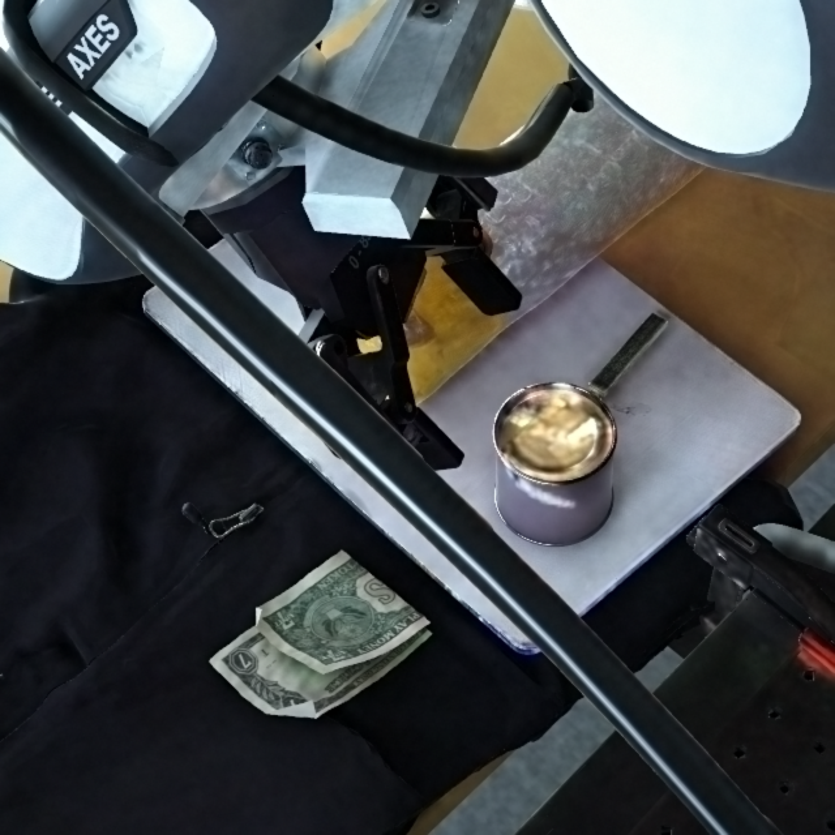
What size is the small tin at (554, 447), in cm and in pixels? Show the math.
Actual size ≈ 7.9 cm
Opposite edges: (554, 382), (554, 546)
Size in pixels = 546 - 382 = 164 px
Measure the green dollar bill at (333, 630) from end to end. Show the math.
Actual size ≈ 8.7 cm
Opposite edges: (249, 701), (386, 587)
Size in pixels = √((386 - 249)² + (701 - 587)²) = 178 px
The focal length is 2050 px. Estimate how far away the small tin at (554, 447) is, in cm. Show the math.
Depth = focal length · actual size / size in pixels = 2050 · 7.9 / 164 = 98.8 cm
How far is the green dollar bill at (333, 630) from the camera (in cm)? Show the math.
Depth = focal length · actual size / size in pixels = 2050 · 8.7 / 178 = 100.2 cm
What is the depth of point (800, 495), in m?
1.843
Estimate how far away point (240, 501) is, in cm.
102.1
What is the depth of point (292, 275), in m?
0.840
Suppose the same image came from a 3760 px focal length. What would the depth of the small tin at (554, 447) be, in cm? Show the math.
Depth = focal length · actual size / size in pixels = 3760 · 7.9 / 164 = 181.1 cm
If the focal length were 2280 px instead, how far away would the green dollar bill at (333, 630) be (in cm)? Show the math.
Depth = focal length · actual size / size in pixels = 2280 · 8.7 / 178 = 111.4 cm
